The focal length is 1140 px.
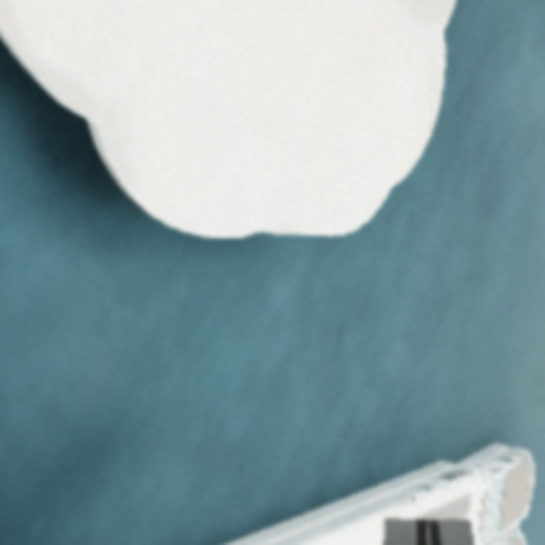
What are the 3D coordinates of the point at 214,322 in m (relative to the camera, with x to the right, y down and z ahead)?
(-0.013, 0.011, 0.259)

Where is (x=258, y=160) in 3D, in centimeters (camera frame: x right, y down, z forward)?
(-0.2, -2.2, 22.4)

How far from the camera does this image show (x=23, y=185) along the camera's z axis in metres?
0.204

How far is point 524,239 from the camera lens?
0.429 m

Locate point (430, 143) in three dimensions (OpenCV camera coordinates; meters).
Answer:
(0.048, -0.039, 0.346)

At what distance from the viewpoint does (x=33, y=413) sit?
0.213 m

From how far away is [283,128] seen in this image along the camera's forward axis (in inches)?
9.28

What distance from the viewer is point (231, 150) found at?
0.218 m

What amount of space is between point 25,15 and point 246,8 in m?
0.064

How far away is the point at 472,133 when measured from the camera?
373 millimetres

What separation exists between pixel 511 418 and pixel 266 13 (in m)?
0.259

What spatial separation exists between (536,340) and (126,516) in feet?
0.849

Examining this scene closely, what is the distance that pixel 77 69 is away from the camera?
17.8 centimetres

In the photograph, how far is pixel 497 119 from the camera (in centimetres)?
39.0

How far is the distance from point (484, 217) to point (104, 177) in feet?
0.657

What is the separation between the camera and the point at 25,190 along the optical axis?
204mm
